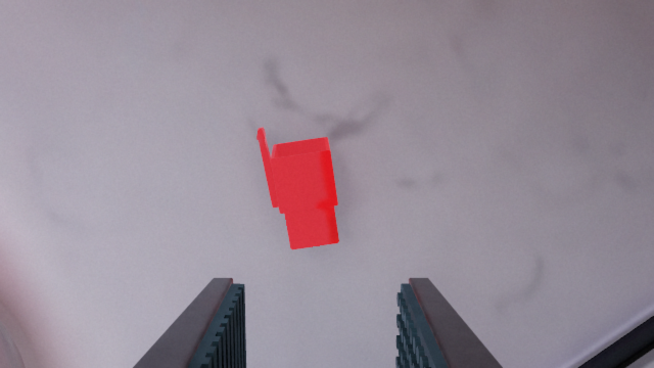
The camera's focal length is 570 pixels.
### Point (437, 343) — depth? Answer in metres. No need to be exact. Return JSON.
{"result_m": 0.10}

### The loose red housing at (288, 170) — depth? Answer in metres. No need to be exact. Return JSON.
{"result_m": 0.16}

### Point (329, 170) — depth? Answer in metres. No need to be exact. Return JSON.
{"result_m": 0.16}

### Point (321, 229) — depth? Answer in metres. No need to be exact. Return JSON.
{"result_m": 0.16}

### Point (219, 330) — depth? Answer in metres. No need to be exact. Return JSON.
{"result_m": 0.10}

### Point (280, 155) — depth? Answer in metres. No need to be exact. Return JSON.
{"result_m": 0.17}

